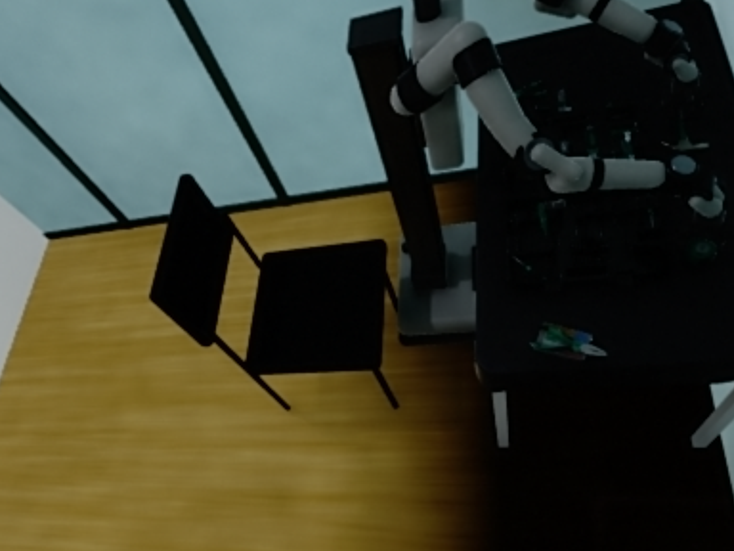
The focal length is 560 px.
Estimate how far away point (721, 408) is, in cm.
154.8
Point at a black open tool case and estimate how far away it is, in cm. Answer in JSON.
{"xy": [614, 207], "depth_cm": 142.1}
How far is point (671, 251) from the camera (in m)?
1.344
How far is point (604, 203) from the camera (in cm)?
141.9
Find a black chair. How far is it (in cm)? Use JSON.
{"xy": [295, 312], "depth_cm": 193.6}
